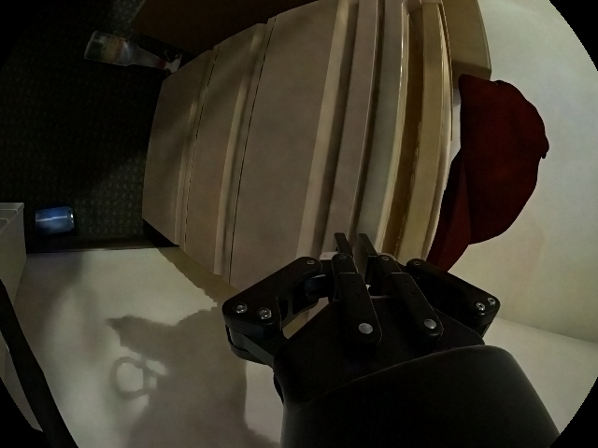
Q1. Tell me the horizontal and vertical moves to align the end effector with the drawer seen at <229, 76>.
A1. 0.149 metres to the left, then 0.181 metres up

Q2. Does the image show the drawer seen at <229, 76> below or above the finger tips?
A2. Above

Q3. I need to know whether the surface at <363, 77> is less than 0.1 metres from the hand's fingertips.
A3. No

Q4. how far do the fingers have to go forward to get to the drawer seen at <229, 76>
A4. Around 0.188 metres

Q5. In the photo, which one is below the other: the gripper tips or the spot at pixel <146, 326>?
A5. The spot at pixel <146, 326>

